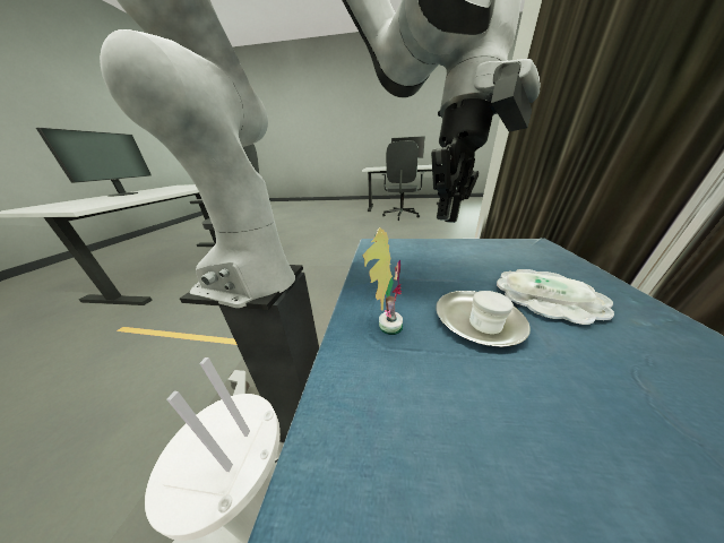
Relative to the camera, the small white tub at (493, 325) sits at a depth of 322 millimeters.
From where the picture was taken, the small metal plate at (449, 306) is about 398 millimeters away.
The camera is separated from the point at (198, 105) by 263 millimeters.
